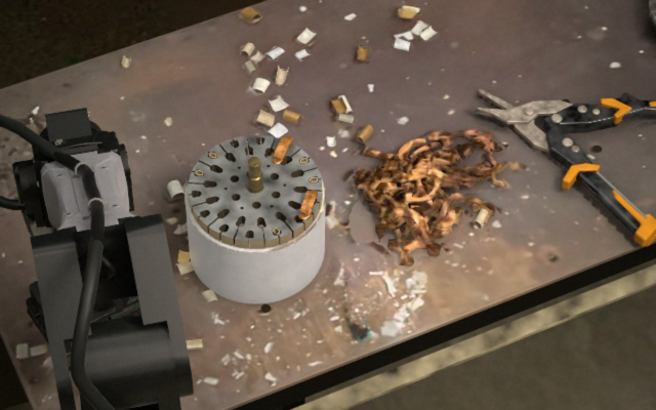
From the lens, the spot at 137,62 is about 1.94 metres away.
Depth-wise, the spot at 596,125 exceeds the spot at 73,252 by 0.64 metres.
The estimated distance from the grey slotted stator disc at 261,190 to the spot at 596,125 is 0.38 metres.
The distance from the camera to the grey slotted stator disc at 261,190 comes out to 1.72 metres.
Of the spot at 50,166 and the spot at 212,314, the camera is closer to the spot at 50,166.
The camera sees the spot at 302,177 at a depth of 1.73 metres.
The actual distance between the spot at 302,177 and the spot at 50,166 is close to 0.37 metres.
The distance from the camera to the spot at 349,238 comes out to 1.81 metres.
